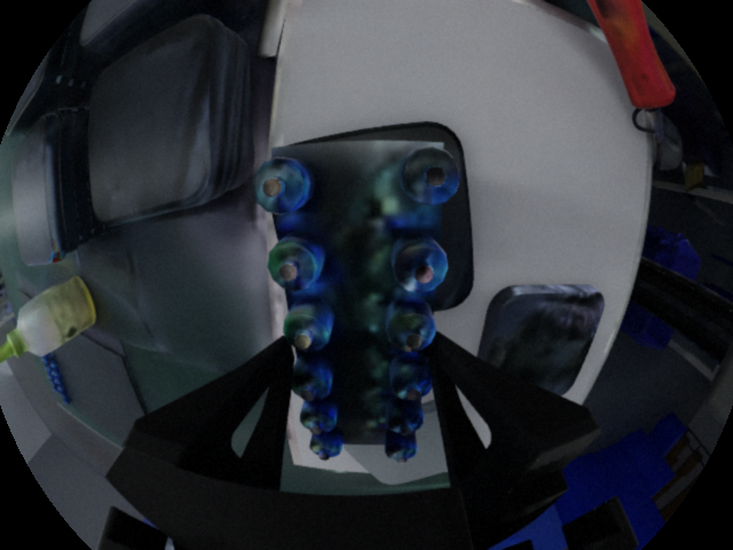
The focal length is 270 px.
> Point the gripper at the cover at pixel x=133, y=158: going by the camera picture, up or down?
A) up
B) down
A) up
> How much further along its pointing direction must the tool tip go to reach the level of the cover at pixel x=133, y=158?
A) 1.0 cm
B) 1.6 cm
C) 3.7 cm
D) 2.4 cm
C) 3.7 cm
> Find the left/right offset of the cover at pixel x=133, y=158 relative to the tips of the gripper.
A) right: 13.0 cm
B) left: 13.0 cm
B) left: 13.0 cm
